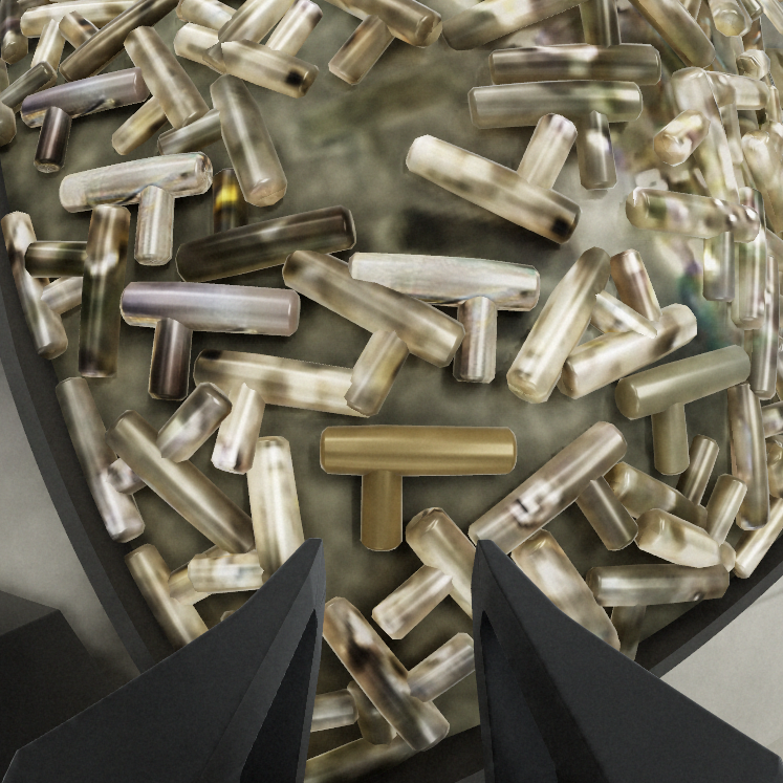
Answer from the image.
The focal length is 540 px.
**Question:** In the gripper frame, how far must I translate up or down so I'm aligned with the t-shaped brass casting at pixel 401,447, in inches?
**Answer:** 0.5in up.

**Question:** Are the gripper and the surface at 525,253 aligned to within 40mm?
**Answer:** No.

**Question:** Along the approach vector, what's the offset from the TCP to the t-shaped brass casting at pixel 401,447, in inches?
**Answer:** 1.0in.

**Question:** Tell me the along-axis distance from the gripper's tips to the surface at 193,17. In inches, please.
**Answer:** 3.5in.

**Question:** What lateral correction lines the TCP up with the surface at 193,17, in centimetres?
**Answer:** 6.6cm left.

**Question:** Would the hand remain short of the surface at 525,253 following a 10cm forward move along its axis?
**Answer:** No.

